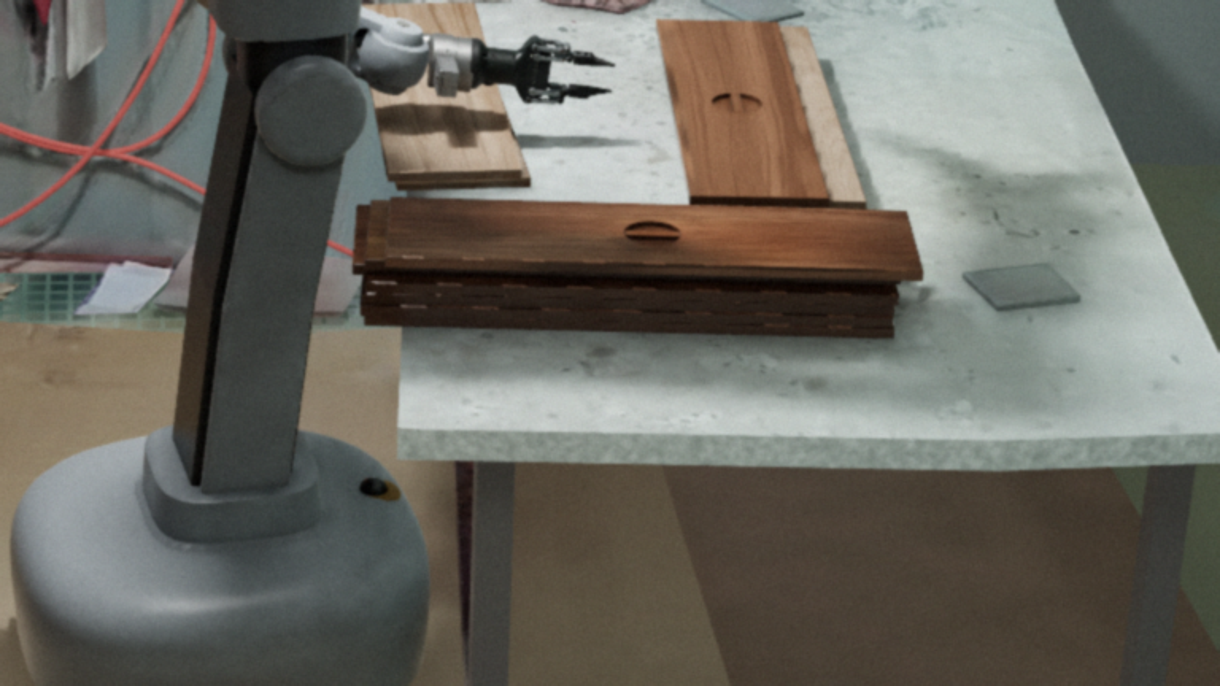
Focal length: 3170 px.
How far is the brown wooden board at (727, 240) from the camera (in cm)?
389.5
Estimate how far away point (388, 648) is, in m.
4.31
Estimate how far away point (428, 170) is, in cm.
424.8
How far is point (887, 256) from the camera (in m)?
3.88
